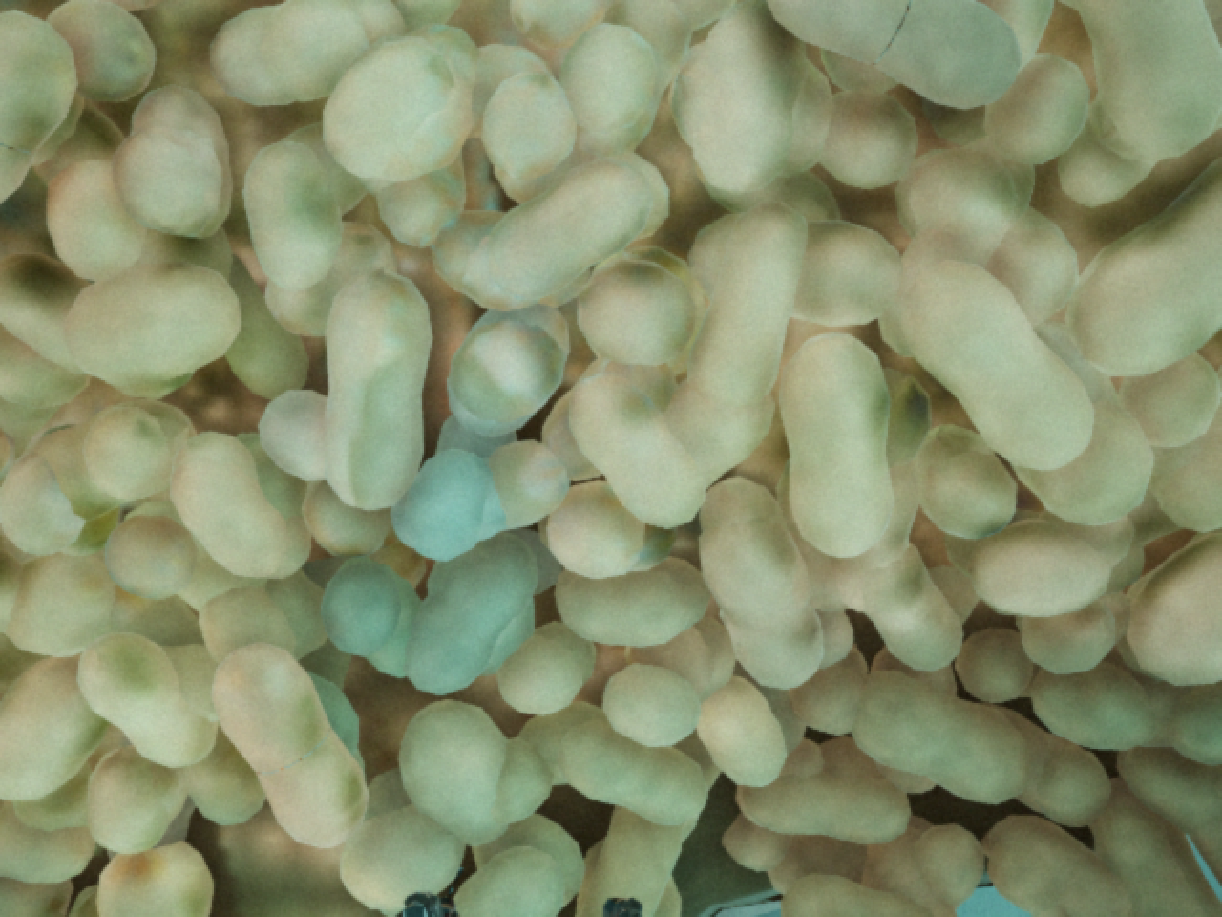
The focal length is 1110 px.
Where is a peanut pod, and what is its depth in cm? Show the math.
Position in the image: (254, 719)
Edges: (232, 652), (301, 756)
Span in pixels = sqrt((301 - 232)**2 + (756 - 652)**2) = 125 px
Actual span ~ 1.7 cm
Depth = focal length * actual span / span in pixels = 1110 * 1.7 / 125 = 15.1 cm
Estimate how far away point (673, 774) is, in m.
0.172
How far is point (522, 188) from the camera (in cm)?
14.2
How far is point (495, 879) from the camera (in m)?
0.165
